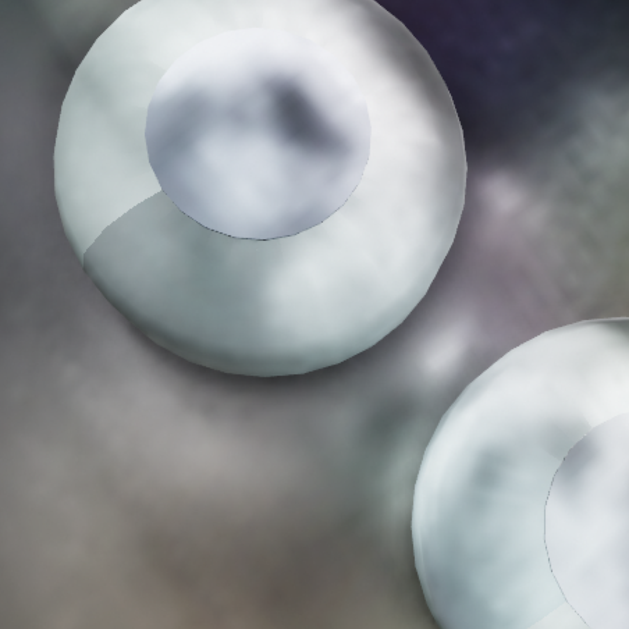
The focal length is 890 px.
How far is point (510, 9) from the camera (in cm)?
17.4
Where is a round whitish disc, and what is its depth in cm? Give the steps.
Position in the image: (245, 216)
Edges: (114, 21), (407, 314)
Size in pixels = sqrt((407 - 114)**2 + (314 - 21)**2) = 414 px
True size ~ 6.5 cm
Distance from the camera = focal length * true size / size in pixels = 890 * 6.5 / 414 = 14.0 cm
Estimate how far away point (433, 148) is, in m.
0.139
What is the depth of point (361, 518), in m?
0.154
